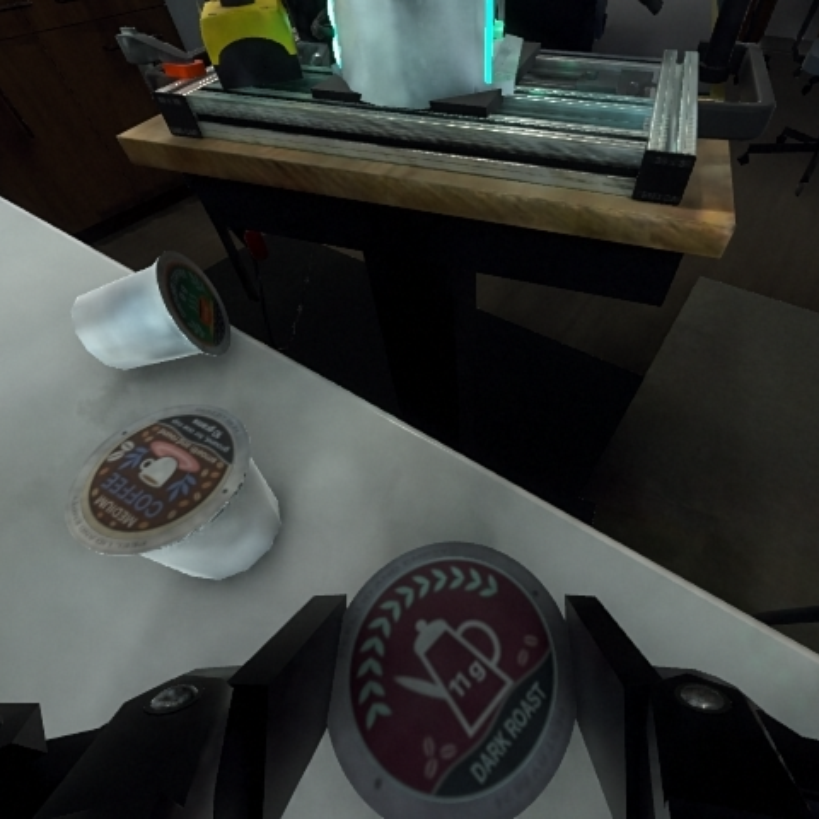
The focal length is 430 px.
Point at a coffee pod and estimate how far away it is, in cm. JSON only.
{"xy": [145, 487], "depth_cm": 12.4}
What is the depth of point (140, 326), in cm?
18.9
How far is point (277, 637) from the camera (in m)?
0.073
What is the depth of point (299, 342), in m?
1.472
